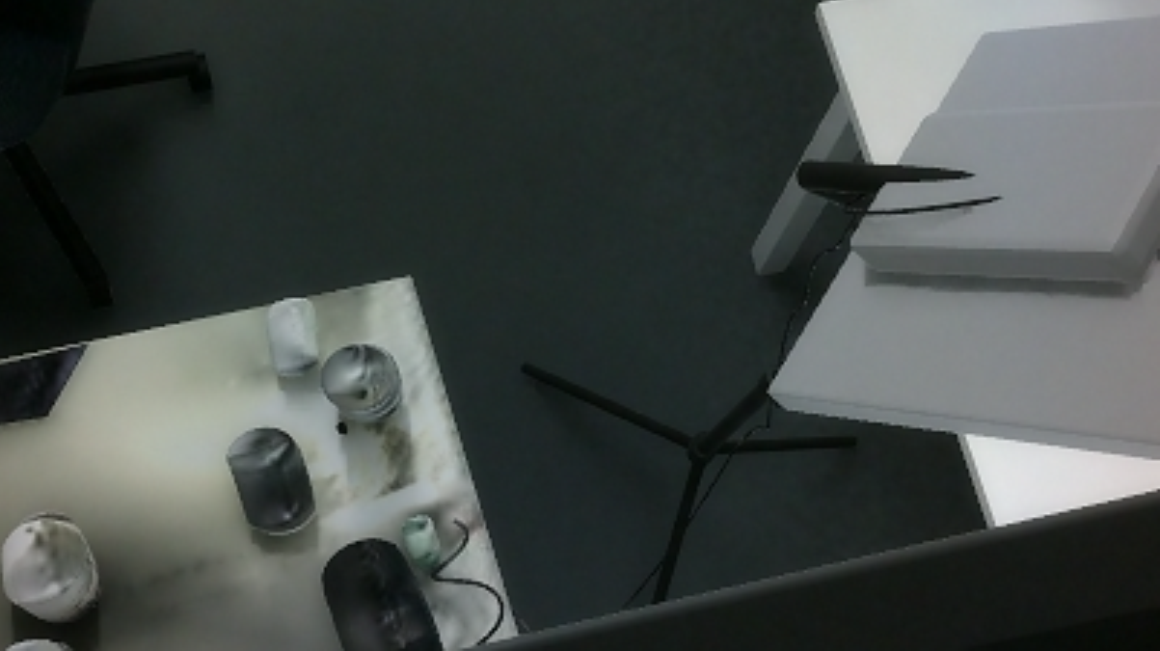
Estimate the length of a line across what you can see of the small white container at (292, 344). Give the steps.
Real span ≈ 8.0 cm
Edge pixels: (292, 298), (292, 376)
Apparent span = 376 - 298 = 78 px
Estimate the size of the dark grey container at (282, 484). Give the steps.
Real span ≈ 10.8 cm
Edge pixels: (254, 428), (290, 532)
Apparent span = sqrt((290 - 254)^2 + (532 - 428)^2) = 110 px
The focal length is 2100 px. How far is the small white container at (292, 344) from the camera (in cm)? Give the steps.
Depth = focal length * real span / apparent span = 2100 * 8.0 / 78 = 215.4 cm
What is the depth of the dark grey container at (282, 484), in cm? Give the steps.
Depth = focal length * real span / apparent span = 2100 * 10.8 / 110 = 206.2 cm
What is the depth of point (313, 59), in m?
3.00
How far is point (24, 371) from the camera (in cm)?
208.4
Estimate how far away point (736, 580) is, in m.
2.78
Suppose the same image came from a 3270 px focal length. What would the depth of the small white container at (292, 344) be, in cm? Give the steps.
Depth = focal length * real span / apparent span = 3270 * 8.0 / 78 = 335.4 cm
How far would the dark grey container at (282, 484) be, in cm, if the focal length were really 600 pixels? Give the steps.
Depth = focal length * real span / apparent span = 600 * 10.8 / 110 = 58.9 cm
